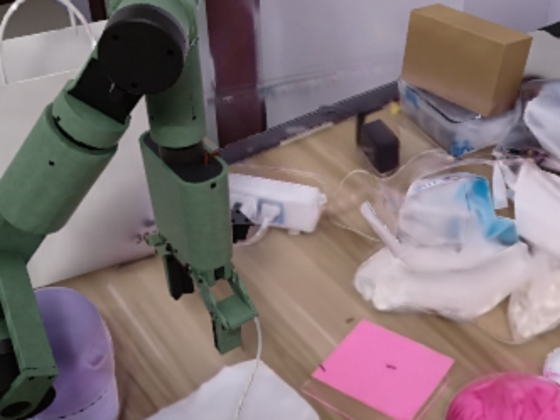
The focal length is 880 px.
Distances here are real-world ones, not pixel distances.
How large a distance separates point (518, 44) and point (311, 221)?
0.361 meters

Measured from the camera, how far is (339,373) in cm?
93.6

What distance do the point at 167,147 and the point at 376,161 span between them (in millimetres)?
568

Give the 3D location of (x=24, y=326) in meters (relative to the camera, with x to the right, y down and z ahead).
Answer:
(-0.202, 0.092, 0.706)

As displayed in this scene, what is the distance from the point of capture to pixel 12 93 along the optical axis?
0.924 meters

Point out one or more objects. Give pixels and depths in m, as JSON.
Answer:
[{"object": "cardboard carton", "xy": [454, 70], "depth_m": 1.214}, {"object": "pink yarn ball", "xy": [501, 410], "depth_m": 0.816}]

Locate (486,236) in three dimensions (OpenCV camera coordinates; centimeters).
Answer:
(24.1, 3.1, 100.9)

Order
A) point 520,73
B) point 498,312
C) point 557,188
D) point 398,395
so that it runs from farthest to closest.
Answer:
1. point 520,73
2. point 557,188
3. point 498,312
4. point 398,395

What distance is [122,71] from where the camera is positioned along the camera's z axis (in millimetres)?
580

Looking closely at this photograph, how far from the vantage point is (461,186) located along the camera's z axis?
3.424 ft

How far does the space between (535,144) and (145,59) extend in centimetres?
74.1

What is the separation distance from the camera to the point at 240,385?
0.928m

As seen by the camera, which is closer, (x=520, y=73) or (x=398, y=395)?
(x=398, y=395)

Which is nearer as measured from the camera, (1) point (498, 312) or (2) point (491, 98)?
(1) point (498, 312)

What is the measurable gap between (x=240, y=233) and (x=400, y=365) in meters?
0.263

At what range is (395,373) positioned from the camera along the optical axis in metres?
0.932

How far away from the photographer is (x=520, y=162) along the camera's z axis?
3.621ft

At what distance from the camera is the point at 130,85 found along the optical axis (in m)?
0.586
